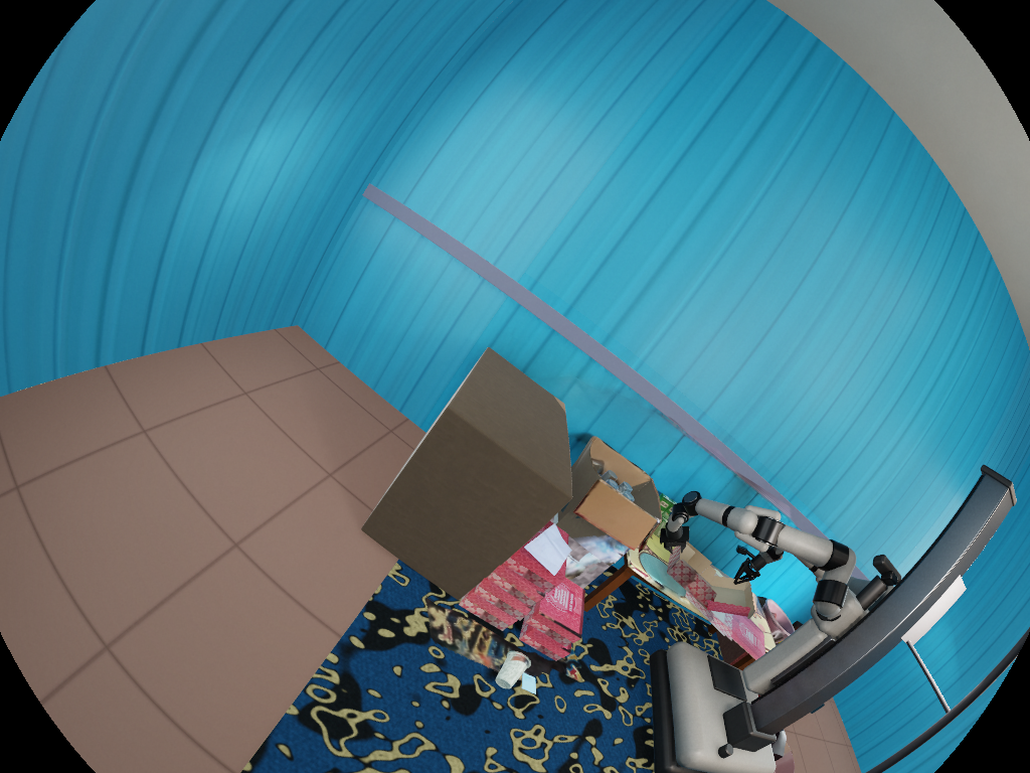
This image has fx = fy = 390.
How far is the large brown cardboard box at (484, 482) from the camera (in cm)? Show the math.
True size ~ 33.3 cm
Endpoints: (422, 437), (544, 525)
Size in the image = sqrt((544 - 422)**2 + (525 - 437)**2) = 150 px
Distance from the camera = focal length * true size / size in the image = 390 * 33.3 / 150 = 86.6 cm
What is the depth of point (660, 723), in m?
0.79
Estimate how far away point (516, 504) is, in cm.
83.9
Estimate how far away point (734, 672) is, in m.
0.97
